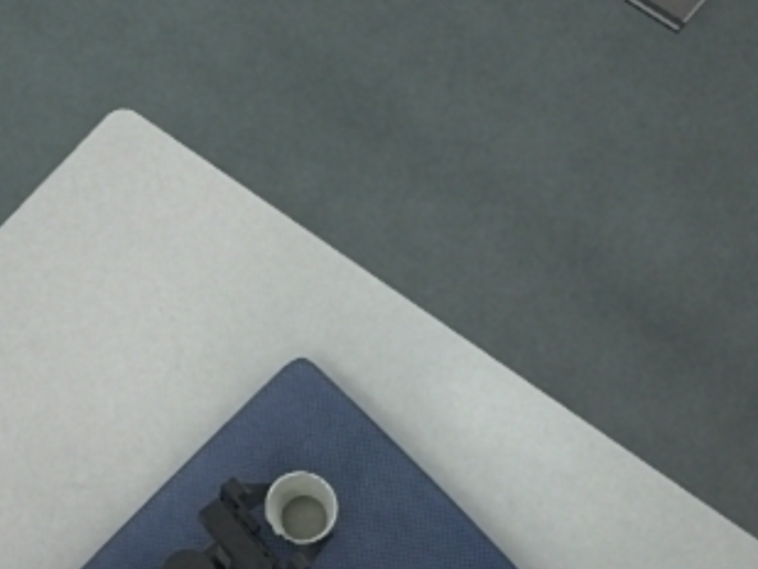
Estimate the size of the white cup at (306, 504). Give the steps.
Actual size ≈ 7.9 cm
Opposite edges: (269, 523), (333, 491)
Size in pixels = sqrt((333 - 269)^2 + (523 - 491)^2) = 72 px
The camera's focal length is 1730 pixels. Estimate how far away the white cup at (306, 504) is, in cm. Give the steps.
Depth = focal length * actual size / size in pixels = 1730 * 7.9 / 72 = 189.8 cm
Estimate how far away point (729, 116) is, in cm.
297.2
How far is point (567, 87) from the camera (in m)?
3.007
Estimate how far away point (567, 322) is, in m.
2.850
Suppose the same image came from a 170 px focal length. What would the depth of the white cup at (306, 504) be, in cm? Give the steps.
Depth = focal length * actual size / size in pixels = 170 * 7.9 / 72 = 18.7 cm
